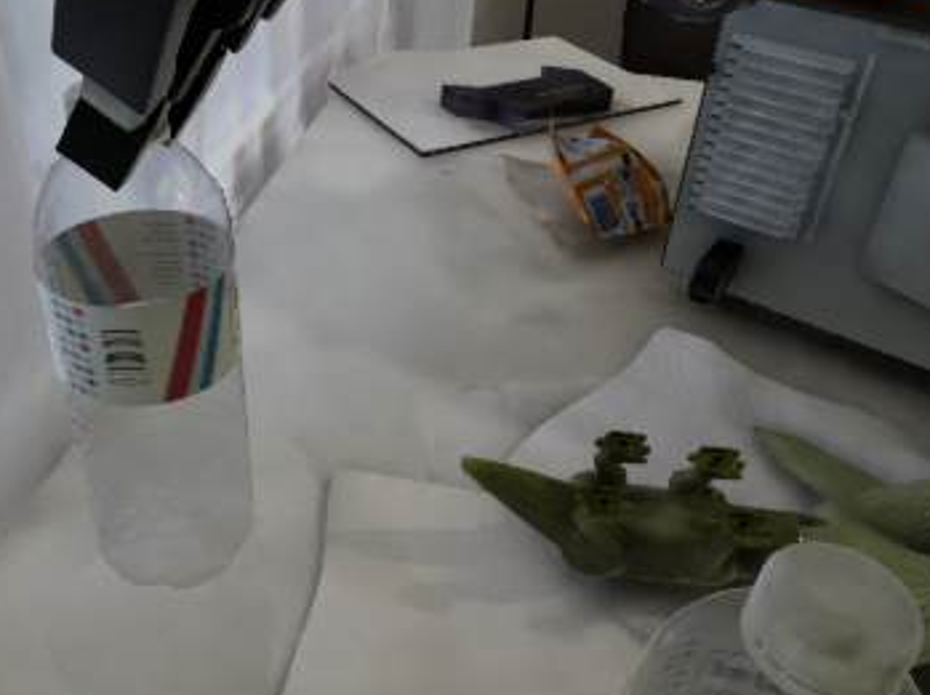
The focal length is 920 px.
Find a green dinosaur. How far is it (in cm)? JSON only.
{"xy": [592, 539], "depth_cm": 39.0}
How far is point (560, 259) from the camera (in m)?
0.643
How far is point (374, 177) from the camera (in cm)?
73.5
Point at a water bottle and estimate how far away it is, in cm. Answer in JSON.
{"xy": [150, 382], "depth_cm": 29.3}
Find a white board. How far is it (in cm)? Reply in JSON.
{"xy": [401, 115], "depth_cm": 82.3}
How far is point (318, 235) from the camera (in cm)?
65.6
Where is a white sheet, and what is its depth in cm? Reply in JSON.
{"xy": [462, 683], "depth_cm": 36.8}
